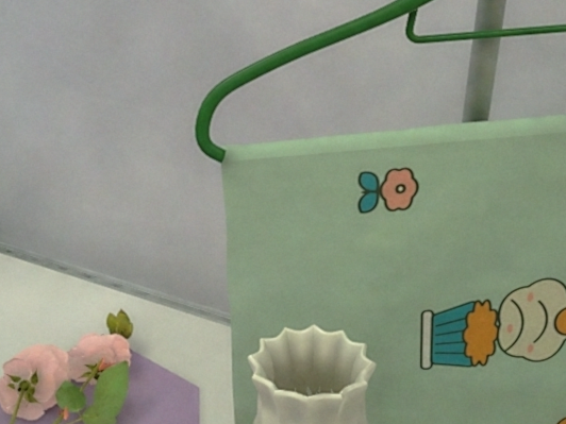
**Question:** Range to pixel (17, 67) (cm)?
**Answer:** 93.2 cm.

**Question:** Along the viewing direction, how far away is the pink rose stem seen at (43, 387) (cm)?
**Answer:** Roughly 71.0 cm.

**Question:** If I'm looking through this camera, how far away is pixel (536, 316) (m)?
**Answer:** 0.540 m.

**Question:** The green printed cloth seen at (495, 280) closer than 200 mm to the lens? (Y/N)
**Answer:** N

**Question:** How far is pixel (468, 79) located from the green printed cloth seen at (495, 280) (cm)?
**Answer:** 14.1 cm

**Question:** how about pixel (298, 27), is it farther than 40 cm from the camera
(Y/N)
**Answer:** Y

